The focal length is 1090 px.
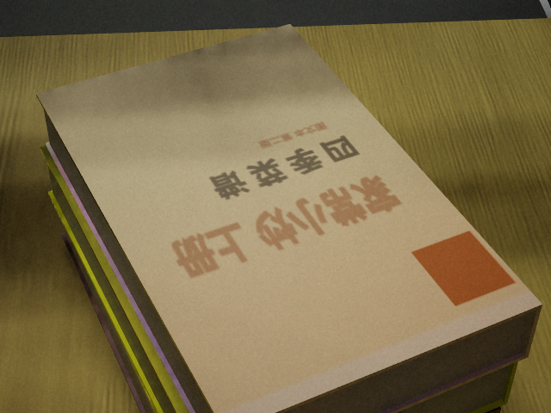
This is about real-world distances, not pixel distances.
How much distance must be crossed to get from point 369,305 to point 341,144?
0.119 metres

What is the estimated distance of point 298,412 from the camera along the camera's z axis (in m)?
0.489

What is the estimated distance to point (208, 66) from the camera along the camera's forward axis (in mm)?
661

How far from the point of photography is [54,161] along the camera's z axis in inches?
25.72

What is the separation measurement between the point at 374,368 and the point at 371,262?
0.218ft

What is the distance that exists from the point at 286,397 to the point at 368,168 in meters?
0.161

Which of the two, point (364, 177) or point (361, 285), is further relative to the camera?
point (364, 177)

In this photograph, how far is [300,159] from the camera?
600 millimetres

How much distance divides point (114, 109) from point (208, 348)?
18.7 centimetres

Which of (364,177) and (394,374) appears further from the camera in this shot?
(364,177)

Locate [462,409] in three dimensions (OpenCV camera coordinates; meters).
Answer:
(0.097, 0.106, 0.567)

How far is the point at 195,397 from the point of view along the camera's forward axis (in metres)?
0.512

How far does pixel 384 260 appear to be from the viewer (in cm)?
54.4

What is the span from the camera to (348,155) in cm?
60.3

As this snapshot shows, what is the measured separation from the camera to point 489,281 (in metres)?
0.535

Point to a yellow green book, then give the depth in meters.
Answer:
[161,380], 0.539 meters

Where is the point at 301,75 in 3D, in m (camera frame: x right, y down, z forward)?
(0.016, -0.079, 0.656)

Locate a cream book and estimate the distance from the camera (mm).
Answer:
(300, 256), 545 mm

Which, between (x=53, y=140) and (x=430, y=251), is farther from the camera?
(x=53, y=140)
